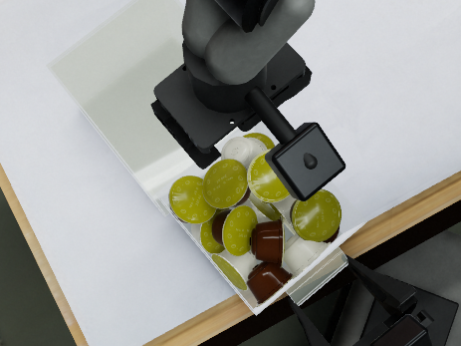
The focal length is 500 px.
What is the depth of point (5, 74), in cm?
66.0
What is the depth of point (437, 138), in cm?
61.1
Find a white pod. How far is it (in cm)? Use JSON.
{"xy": [299, 248], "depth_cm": 52.3}
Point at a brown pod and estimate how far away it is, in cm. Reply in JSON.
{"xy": [274, 232], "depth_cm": 52.6}
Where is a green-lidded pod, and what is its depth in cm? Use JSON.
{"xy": [321, 214], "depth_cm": 52.1}
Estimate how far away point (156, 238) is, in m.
0.613
